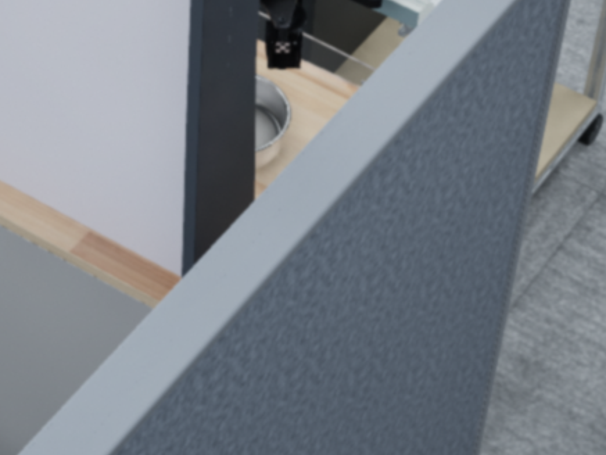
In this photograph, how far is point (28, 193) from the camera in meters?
1.732

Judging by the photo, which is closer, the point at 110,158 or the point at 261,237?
the point at 261,237

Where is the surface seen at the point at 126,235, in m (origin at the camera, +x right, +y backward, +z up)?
(-0.136, -1.692, -0.006)

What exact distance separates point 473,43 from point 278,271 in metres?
0.254

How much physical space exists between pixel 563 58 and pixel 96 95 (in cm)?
127.0

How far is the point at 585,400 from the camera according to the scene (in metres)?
2.402

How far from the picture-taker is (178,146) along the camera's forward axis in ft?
5.205

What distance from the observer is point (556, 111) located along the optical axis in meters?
2.579

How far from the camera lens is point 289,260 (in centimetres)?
140.0

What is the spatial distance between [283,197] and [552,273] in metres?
1.141

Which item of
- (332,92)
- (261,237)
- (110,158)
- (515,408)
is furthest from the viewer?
(515,408)

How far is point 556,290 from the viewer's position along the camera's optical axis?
2507 mm

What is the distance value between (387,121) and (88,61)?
24.2cm

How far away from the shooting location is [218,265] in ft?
4.534

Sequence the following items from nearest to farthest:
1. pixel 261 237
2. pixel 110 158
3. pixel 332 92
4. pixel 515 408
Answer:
pixel 261 237
pixel 110 158
pixel 332 92
pixel 515 408

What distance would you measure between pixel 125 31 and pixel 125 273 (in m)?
0.227

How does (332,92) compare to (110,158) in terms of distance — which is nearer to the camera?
(110,158)

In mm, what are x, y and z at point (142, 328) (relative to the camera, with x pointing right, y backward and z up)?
(-98, -1343, -62)

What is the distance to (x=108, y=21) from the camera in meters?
1.542

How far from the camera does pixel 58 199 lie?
1.713 meters

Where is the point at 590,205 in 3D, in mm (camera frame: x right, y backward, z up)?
(338, -2601, 25)

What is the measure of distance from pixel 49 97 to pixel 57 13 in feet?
0.296
